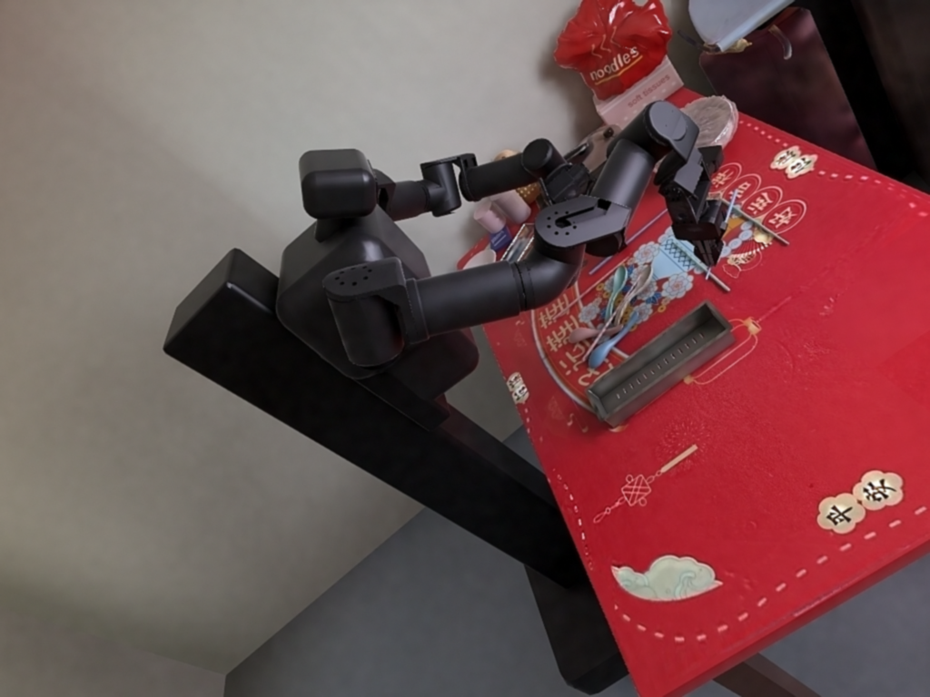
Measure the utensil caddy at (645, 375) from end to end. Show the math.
True size ≈ 28.9 cm
Endpoints: (595, 412), (724, 317)
Size in the image = √((724 - 595)² + (412 - 317)²) = 160 px
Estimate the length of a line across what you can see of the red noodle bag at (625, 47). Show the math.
True size ≈ 25.6 cm
Endpoints: (579, 7), (652, 71)
Size in the image = √((652 - 579)² + (71 - 7)²) = 97 px
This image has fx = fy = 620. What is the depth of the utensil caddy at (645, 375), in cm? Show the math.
Depth = focal length × true size / size in the image = 620 × 28.9 / 160 = 112.0 cm
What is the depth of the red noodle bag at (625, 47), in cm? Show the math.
Depth = focal length × true size / size in the image = 620 × 25.6 / 97 = 163.6 cm
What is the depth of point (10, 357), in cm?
185.2
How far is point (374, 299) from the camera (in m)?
0.841
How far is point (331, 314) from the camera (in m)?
0.990
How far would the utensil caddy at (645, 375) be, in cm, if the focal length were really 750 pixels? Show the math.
Depth = focal length × true size / size in the image = 750 × 28.9 / 160 = 135.5 cm
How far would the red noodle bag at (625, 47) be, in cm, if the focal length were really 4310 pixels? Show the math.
Depth = focal length × true size / size in the image = 4310 × 25.6 / 97 = 1137.5 cm
